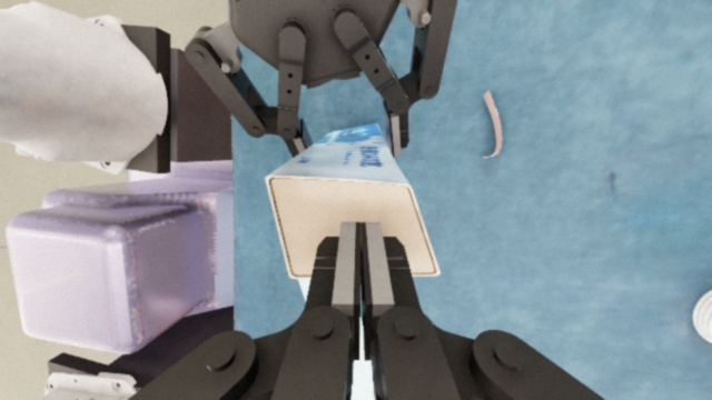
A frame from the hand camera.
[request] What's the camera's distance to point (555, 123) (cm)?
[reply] Roughly 28.4 cm from the viewpoint.
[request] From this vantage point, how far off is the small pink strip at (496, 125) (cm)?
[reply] Depth: 28.5 cm.
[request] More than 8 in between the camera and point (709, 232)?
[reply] Yes
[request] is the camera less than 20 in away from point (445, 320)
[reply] Yes
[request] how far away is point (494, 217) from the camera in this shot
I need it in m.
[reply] Close to 0.309 m.
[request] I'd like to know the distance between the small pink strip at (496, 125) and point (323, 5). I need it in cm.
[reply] Straight line: 22.3 cm.
